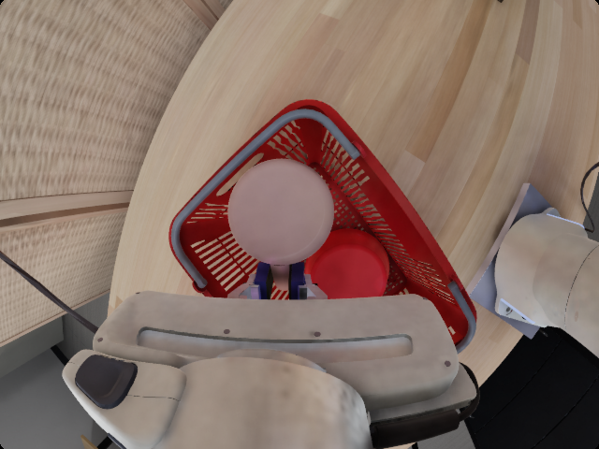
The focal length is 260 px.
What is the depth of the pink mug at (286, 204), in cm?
18.9
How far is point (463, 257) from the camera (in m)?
0.323
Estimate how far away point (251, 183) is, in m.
0.181
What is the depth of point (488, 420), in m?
0.407
